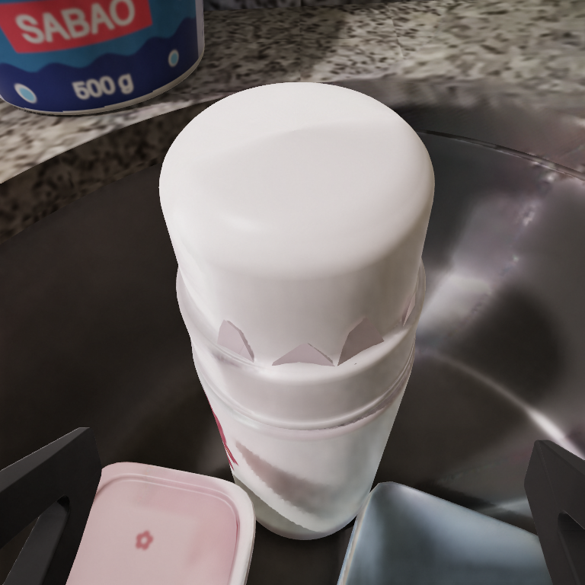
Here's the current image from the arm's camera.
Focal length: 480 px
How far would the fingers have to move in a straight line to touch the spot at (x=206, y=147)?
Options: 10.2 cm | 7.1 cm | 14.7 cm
7.1 cm
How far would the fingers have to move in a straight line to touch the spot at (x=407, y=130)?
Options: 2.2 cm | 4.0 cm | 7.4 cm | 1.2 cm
7.4 cm
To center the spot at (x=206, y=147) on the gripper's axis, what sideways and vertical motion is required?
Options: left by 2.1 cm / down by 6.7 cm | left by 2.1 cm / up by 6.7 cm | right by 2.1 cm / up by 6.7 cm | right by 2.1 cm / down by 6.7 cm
left by 2.1 cm / up by 6.7 cm
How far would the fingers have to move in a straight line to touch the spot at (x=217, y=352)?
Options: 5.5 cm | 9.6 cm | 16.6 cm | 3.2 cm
3.2 cm
